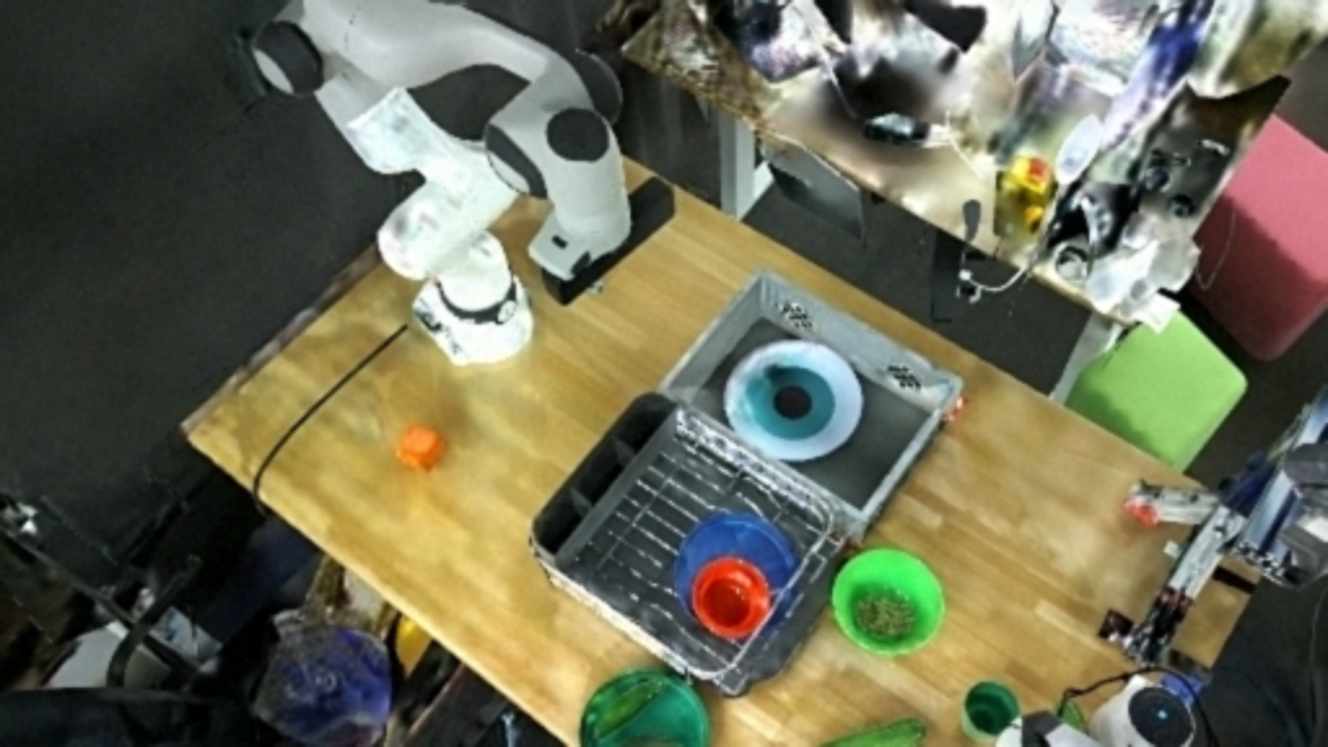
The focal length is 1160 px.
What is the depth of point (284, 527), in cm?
242.3
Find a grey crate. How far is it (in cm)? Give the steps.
Position in the image: (859, 475)
Edge pixels: (710, 325), (912, 469)
Apparent size = √((912 - 710)² + (469 - 325)²) = 248 px
Actual size ≈ 39.6 cm
Distance from the camera = focal length · actual size / apparent size = 1160 · 39.6 / 248 = 185.2 cm
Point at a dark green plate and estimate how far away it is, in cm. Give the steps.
Position in the image: (683, 714)
Edge pixels: (586, 708), (704, 708)
Apparent size = 704 - 586 = 118 px
Actual size ≈ 17.4 cm
Distance from the camera = focal length · actual size / apparent size = 1160 · 17.4 / 118 = 171.1 cm
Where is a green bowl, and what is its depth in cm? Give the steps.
Position in the image: (880, 582)
Edge pixels: (833, 601), (943, 601)
Apparent size = 943 - 833 = 110 px
Actual size ≈ 16.0 cm
Distance from the camera = focal length · actual size / apparent size = 1160 · 16.0 / 110 = 168.7 cm
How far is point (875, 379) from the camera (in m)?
1.946
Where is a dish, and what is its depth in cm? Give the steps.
Position in the image: (805, 392)
Edge pixels: (734, 369), (852, 429)
Apparent size = √((852 - 734)² + (429 - 369)²) = 132 px
Actual size ≈ 22.3 cm
Distance from the camera = focal length · actual size / apparent size = 1160 · 22.3 / 132 = 196.0 cm
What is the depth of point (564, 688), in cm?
172.7
